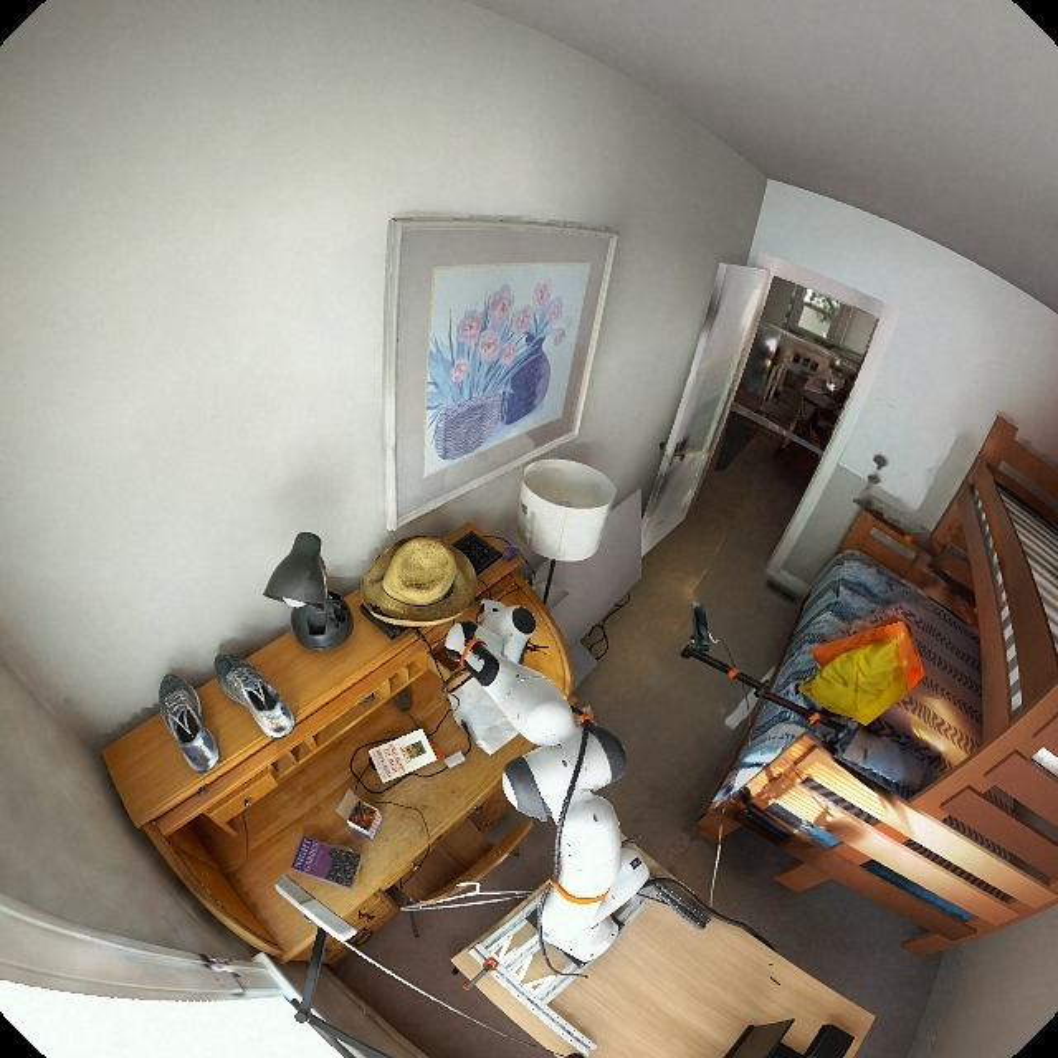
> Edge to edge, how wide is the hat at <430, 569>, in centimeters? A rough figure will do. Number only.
32
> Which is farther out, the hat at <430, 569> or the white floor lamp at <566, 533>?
white floor lamp
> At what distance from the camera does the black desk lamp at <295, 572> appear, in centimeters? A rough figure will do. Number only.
80
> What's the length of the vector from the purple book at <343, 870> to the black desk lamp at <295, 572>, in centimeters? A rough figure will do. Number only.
82
